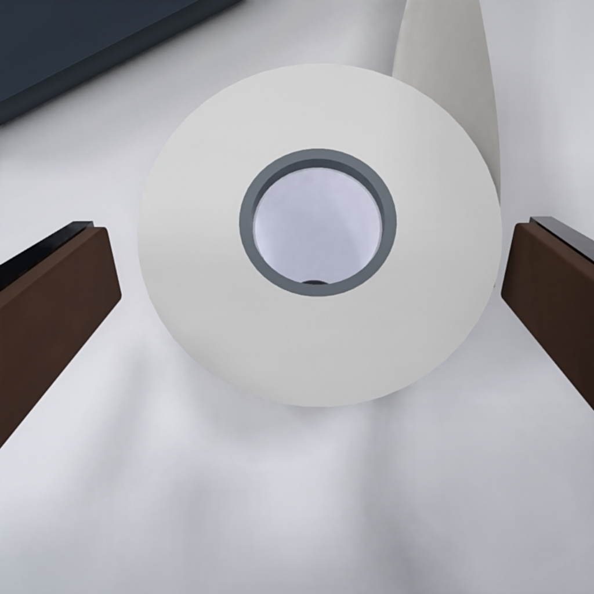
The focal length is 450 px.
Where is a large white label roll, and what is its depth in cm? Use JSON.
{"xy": [426, 158], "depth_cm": 7.9}
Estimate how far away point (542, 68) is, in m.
0.18
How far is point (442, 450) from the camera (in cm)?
14.9
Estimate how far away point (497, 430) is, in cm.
15.0
